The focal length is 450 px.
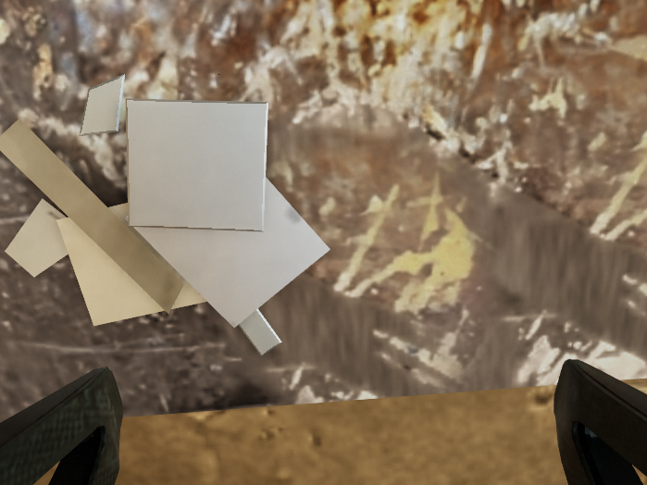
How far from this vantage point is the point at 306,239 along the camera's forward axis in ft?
0.907

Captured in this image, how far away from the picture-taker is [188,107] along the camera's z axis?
0.246m

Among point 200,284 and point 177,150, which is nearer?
point 177,150

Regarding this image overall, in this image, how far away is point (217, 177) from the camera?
0.258 meters

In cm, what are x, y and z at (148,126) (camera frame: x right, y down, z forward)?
(-9.7, -6.5, 24.7)

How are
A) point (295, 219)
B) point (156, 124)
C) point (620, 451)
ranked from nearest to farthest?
point (620, 451) < point (156, 124) < point (295, 219)

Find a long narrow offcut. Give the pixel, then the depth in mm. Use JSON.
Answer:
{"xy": [119, 250], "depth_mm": 272}

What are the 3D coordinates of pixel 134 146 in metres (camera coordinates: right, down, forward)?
(-0.106, -0.054, 0.249)

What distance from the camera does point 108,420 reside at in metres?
0.094

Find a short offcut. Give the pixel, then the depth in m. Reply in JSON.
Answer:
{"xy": [102, 104], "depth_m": 0.254}

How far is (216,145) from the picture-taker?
25.3 cm

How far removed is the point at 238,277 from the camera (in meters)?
0.278

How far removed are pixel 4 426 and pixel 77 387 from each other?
0.60 inches

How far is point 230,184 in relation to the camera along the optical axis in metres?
0.260

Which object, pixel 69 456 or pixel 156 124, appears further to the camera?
pixel 156 124

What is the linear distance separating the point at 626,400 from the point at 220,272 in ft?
0.750

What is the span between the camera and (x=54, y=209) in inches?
10.68

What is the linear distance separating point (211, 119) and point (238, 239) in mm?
71
